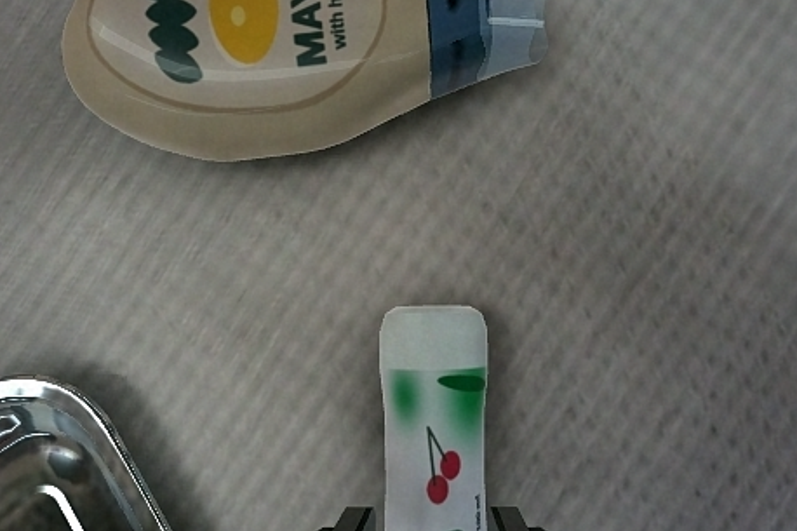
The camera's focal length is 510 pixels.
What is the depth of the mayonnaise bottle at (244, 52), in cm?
15.6
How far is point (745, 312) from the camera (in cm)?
19.4
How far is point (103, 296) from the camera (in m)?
0.194
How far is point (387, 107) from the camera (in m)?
0.171
